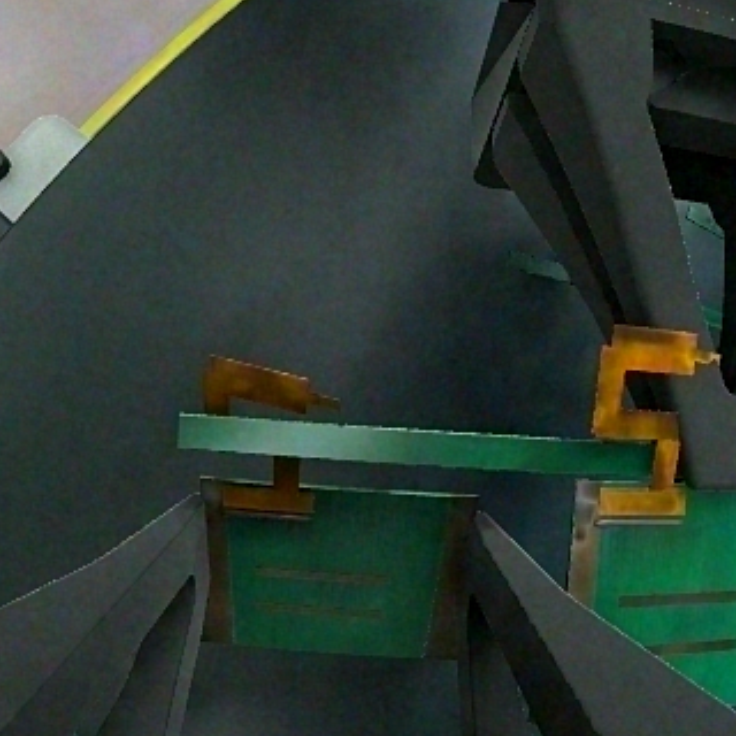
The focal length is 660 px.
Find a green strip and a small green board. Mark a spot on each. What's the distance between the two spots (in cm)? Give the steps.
Green strip: at (350, 440), depth ≈ 9.5 cm
Small green board: at (279, 553), depth ≈ 11.2 cm
Difference across the image ≈ 2.4 cm
Depth difference = 11.2 - 9.5 = 1.7 cm
Distance = √(difference across the image² + depth difference²) = √(2.4² + 1.7²) = 2.9 cm
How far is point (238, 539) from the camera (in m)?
0.111
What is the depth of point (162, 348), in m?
0.177
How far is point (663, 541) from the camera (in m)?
0.093
